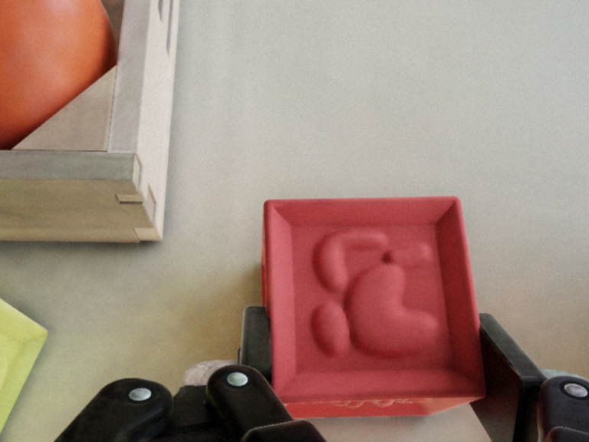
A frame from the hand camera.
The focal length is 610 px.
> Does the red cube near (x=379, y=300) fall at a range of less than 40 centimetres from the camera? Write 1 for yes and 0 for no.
1
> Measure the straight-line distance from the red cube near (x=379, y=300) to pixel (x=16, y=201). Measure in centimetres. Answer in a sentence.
The distance of the red cube near (x=379, y=300) from pixel (x=16, y=201) is about 11 centimetres.
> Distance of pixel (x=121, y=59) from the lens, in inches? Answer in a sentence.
Pixel (x=121, y=59) lies at roughly 7 inches from the camera.
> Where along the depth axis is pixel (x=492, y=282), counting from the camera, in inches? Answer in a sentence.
The camera is separated from pixel (x=492, y=282) by 9 inches.
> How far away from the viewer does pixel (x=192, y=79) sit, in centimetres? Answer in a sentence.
The distance between the lens and pixel (x=192, y=79) is 24 centimetres.
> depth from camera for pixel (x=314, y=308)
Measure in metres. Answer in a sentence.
From the viewpoint of this photo, pixel (x=314, y=308) is 0.16 metres away.
